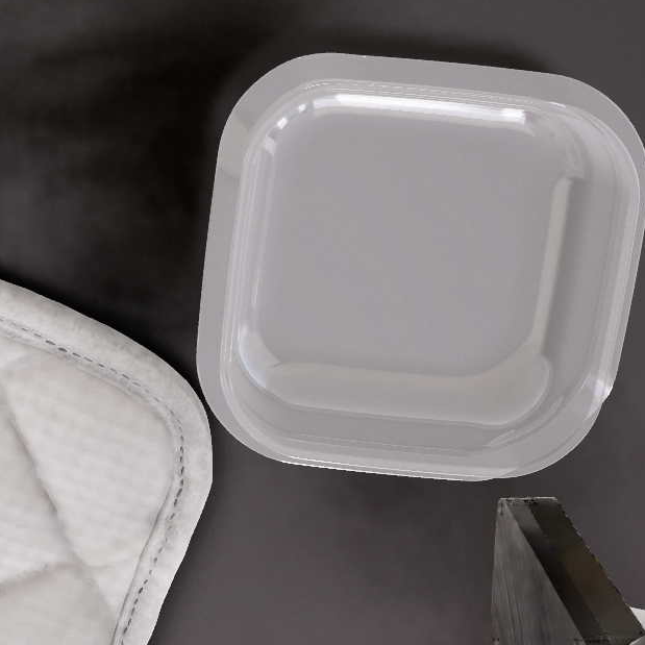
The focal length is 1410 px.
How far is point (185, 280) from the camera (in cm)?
33.4
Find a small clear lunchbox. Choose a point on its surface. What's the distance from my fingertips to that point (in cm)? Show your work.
Where the fingertips would meet: pixel (179, 521), depth ≈ 20.3 cm
Small clear lunchbox: pixel (473, 351), depth ≈ 33.5 cm
Forward = object depth - fingertip depth = 33.5 - 20.3 = 13.2 cm
Right of the fingertips ≈ 7.4 cm
Down from the fingertips ≈ -1.3 cm
Total distance = √(forward² + right² + down²) = √(13.2² + 7.4² + (-1.3)²) = 15.2 cm
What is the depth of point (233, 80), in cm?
32.2
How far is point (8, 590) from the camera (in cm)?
34.5
